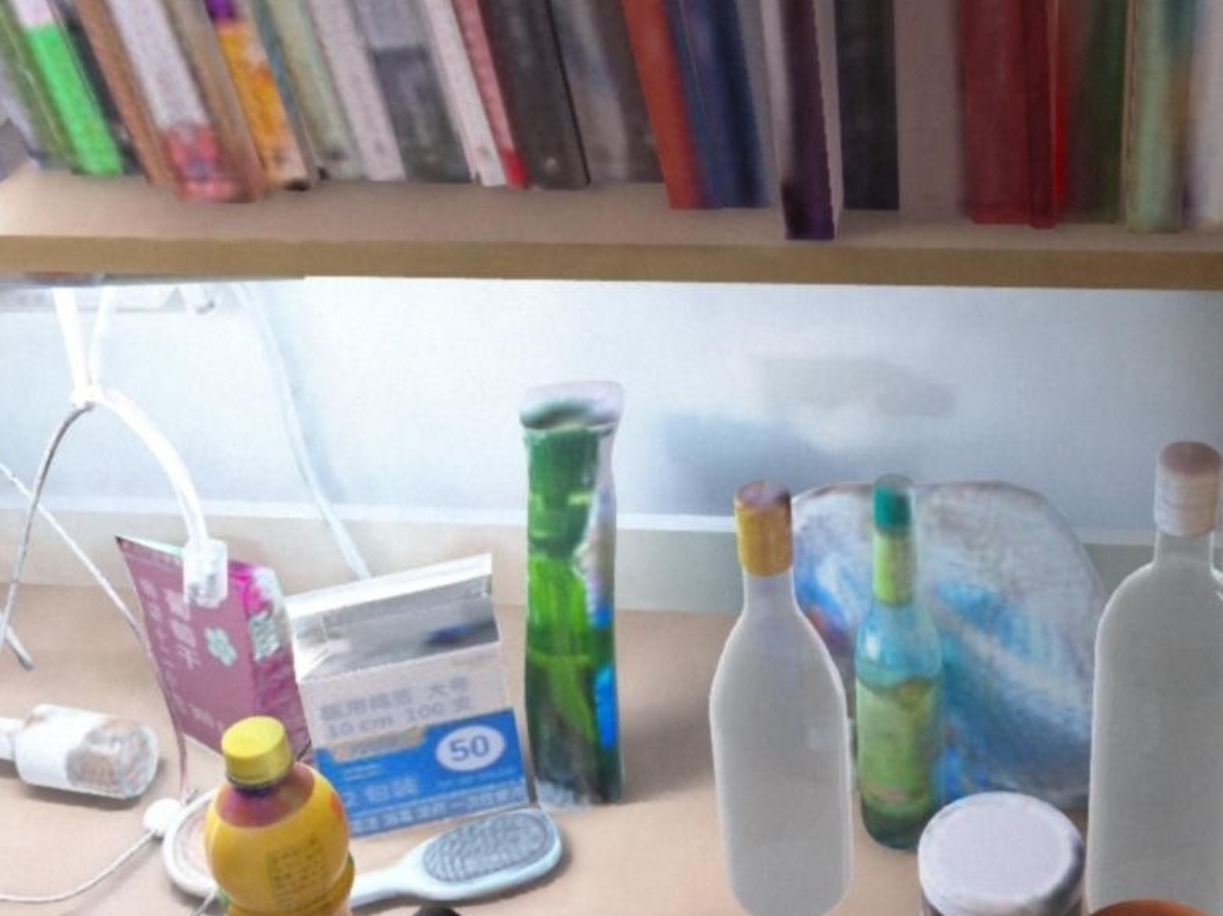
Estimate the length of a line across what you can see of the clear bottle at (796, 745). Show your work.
Real size ≈ 7.3 cm
Edge pixels: (712, 750), (848, 743)
Size in pixels = sqrt((848 - 712)^2 + (750 - 743)^2) = 136 px
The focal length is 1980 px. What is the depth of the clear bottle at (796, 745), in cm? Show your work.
Depth = focal length * real size / size in pixels = 1980 * 7.3 / 136 = 106.3 cm
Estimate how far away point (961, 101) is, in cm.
79.7
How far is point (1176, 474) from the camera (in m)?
0.935
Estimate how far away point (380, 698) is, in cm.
113.1
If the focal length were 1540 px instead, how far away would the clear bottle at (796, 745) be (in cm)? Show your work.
Depth = focal length * real size / size in pixels = 1540 * 7.3 / 136 = 82.7 cm
